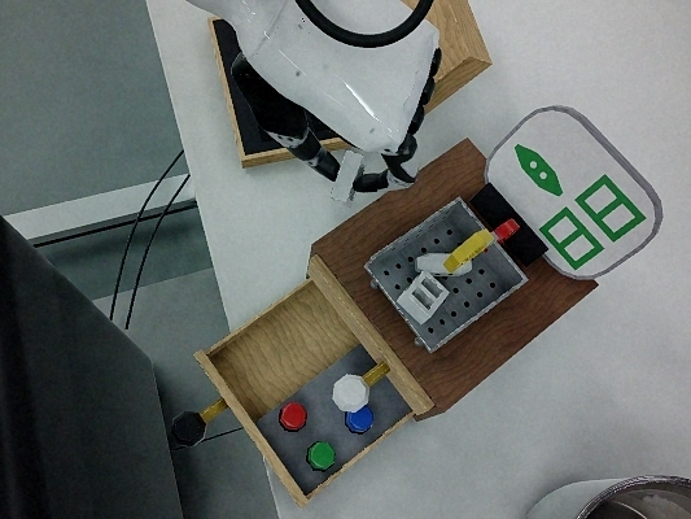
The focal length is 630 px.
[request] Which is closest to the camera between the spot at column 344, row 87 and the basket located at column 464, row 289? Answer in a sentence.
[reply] Between the basket located at column 464, row 289 and the spot at column 344, row 87, the nearer to the camera turns out to be the spot at column 344, row 87.
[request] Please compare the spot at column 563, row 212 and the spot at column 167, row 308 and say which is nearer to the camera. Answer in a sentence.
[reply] Of the spot at column 167, row 308 and the spot at column 563, row 212, the one nearer the lens is the spot at column 563, row 212.
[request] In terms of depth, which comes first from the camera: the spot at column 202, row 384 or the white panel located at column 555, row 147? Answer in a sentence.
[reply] Depth-wise, of the spot at column 202, row 384 and the white panel located at column 555, row 147, the nearer is the white panel located at column 555, row 147.
